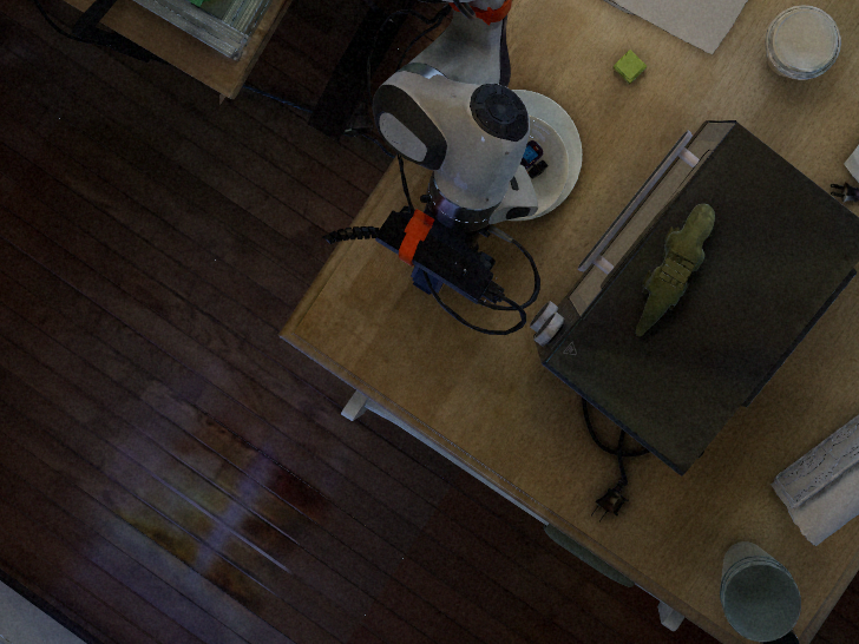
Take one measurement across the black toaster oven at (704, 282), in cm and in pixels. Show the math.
True size ≈ 35.4 cm
Endpoints: (601, 411), (797, 169)
Size in the image = √((797 − 601)² + (411 − 169)²) = 311 px
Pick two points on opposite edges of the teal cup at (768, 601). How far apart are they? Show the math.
True size ≈ 9.1 cm
Endpoints: (722, 601), (801, 601)
Size in the image = 801 − 722 = 79 px
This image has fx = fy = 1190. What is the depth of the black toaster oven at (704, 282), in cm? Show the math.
Distance from the camera = focal length × true size ÷ size in the image = 1190 × 35.4 ÷ 311 = 135.5 cm
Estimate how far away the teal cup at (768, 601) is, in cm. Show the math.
Distance from the camera = focal length × true size ÷ size in the image = 1190 × 9.1 ÷ 79 = 137.1 cm
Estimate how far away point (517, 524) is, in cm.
247.0
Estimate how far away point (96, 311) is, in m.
2.558
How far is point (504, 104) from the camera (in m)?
1.277
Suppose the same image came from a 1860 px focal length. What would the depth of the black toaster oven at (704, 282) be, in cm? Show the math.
Distance from the camera = focal length × true size ÷ size in the image = 1860 × 35.4 ÷ 311 = 211.7 cm
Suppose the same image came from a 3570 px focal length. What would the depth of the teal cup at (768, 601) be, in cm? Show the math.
Distance from the camera = focal length × true size ÷ size in the image = 3570 × 9.1 ÷ 79 = 411.2 cm
